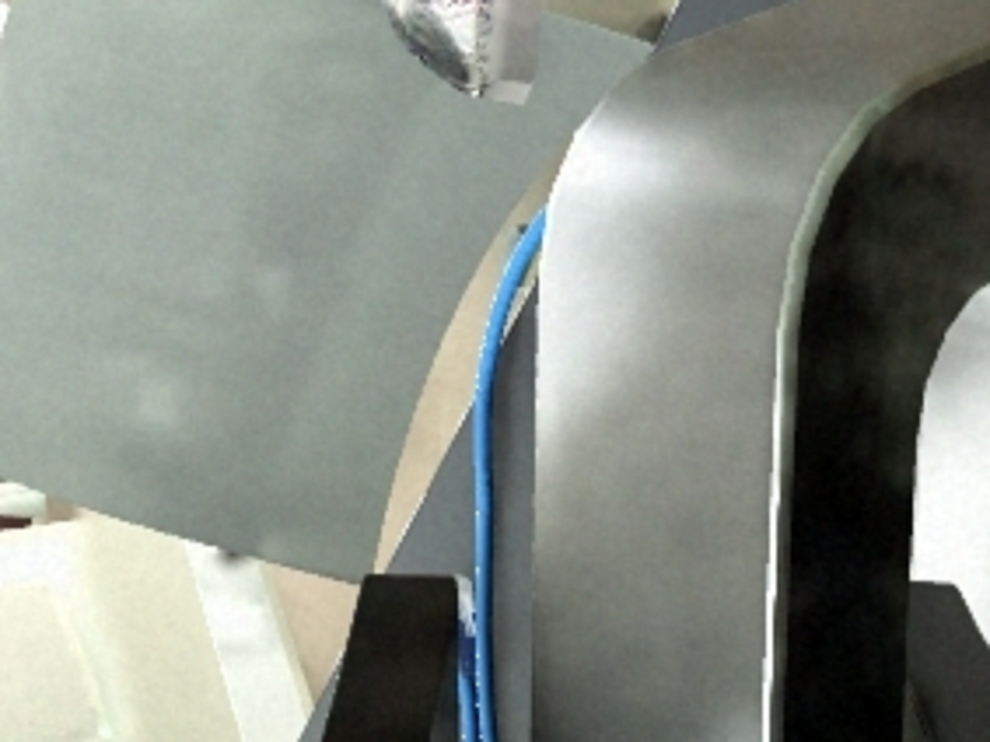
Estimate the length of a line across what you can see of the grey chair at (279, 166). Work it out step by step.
Physical size ≈ 30.2 cm
Edges: (7, 20), (475, 272)
Size in the image = sqrt((475 - 7)^2 + (272 - 20)^2) = 532 px
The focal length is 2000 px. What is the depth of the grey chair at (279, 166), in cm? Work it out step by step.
Distance = focal length * physical size / size in the image = 2000 * 30.2 / 532 = 113.5 cm
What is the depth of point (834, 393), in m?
0.12
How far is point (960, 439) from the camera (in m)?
0.16
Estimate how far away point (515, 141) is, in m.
1.09
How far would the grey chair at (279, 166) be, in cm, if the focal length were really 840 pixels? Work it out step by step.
Distance = focal length * physical size / size in the image = 840 * 30.2 / 532 = 47.7 cm
